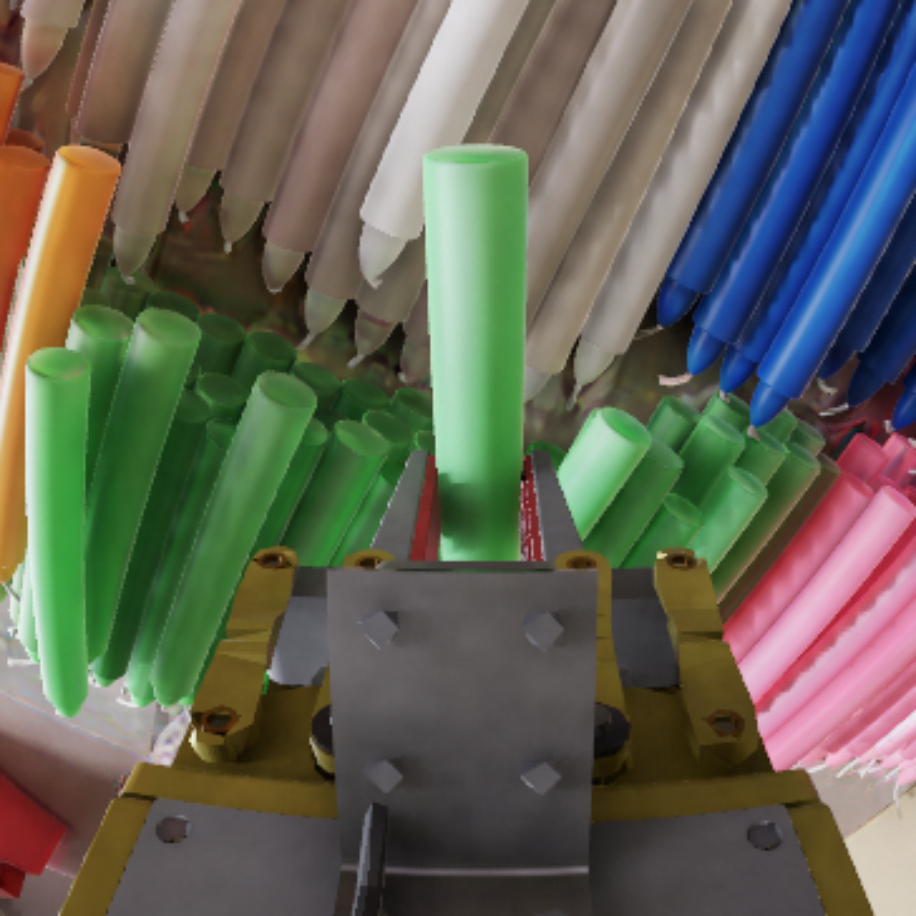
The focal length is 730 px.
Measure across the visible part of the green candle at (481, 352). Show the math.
Actual span ≈ 2.2 cm
Edges: (430, 352), (525, 352)
Apparent span = 525 − 430 = 95 px
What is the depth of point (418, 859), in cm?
6.8
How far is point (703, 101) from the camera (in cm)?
25.4
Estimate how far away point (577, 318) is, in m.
0.294
